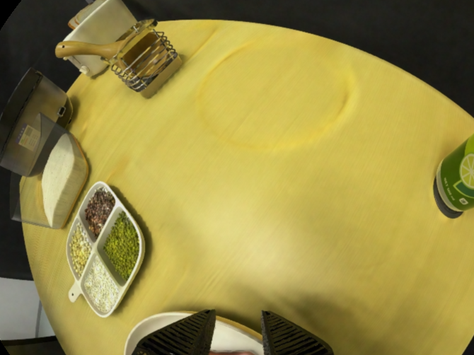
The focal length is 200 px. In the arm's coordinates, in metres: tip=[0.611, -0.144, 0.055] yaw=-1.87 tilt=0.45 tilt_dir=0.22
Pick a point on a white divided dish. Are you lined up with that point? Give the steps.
White divided dish: at (105, 230)
Spot straight below the gripper: (259, 292)
Gap right in the image: about -0.202 m
Gap up in the image: about 0.051 m
Image right, in the arm's axes = (cos(yaw), sin(yaw)) = (cos(-1.87), sin(-1.87)) = (-0.295, -0.956)
Image up, in the arm's axes = (-sin(yaw), cos(yaw)) = (0.956, -0.295)
Move = gap right * image right + gap up * image up = -0.202 * (-0.295, -0.956) + 0.051 * (0.956, -0.295) = (0.108, 0.178) m
New position = tip + move = (0.611, -0.144) + (0.108, 0.178) = (0.719, 0.034) m
Distance to move = sqrt(0.108^2 + 0.178^2) = 0.208 m
Lined up (within 0.02 m)? 0.208 >= 0.02, so no
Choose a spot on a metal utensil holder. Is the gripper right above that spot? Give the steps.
Metal utensil holder: at (151, 84)
Spot straight below the gripper: (259, 292)
Gap right in the image: about -0.173 m
Gap up in the image: about 0.286 m
Image right, in the arm's axes = (cos(yaw), sin(yaw)) = (cos(-1.87), sin(-1.87)) = (-0.295, -0.956)
Image up, in the arm's axes = (-sin(yaw), cos(yaw)) = (0.956, -0.295)
Move = gap right * image right + gap up * image up = -0.173 * (-0.295, -0.956) + 0.286 * (0.956, -0.295) = (0.324, 0.081) m
New position = tip + move = (0.611, -0.144) + (0.324, 0.081) = (0.935, -0.063) m
Distance to move = sqrt(0.324^2 + 0.081^2) = 0.334 m
Lined up (within 0.02 m)? 0.334 >= 0.02, so no
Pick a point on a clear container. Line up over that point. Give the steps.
Clear container: at (47, 203)
Spot straight below the gripper: (259, 292)
Gap right in the image: about -0.336 m
Gap up in the image: about 0.078 m
Image right, in the arm's axes = (cos(yaw), sin(yaw)) = (cos(-1.87), sin(-1.87)) = (-0.295, -0.956)
Image up, in the arm's axes = (-sin(yaw), cos(yaw)) = (0.956, -0.295)
Move = gap right * image right + gap up * image up = -0.336 * (-0.295, -0.956) + 0.078 * (0.956, -0.295) = (0.174, 0.298) m
New position = tip + move = (0.611, -0.144) + (0.174, 0.298) = (0.785, 0.154) m
Distance to move = sqrt(0.174^2 + 0.298^2) = 0.345 m
Lined up before moving (within 0.02 m)? 0.345 >= 0.02, so no
